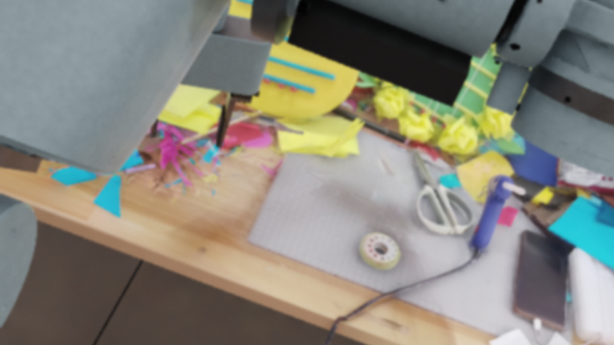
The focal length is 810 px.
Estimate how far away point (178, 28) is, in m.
0.45
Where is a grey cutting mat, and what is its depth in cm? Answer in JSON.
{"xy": [334, 191], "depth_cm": 114.6}
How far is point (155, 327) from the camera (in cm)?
177.9
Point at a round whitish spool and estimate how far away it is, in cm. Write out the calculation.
Pixel: (379, 239)
Edge pixels: (360, 241), (397, 259)
Size in pixels = √((397 − 360)² + (259 − 241)²) = 41 px
True size ≈ 5.5 cm
Distance from the camera = focal length × true size / size in pixels = 810 × 5.5 / 41 = 108.7 cm
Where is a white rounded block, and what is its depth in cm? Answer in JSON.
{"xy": [601, 316], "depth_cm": 109.0}
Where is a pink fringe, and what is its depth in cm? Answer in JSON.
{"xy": [167, 149], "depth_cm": 108.6}
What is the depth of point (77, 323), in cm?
173.2
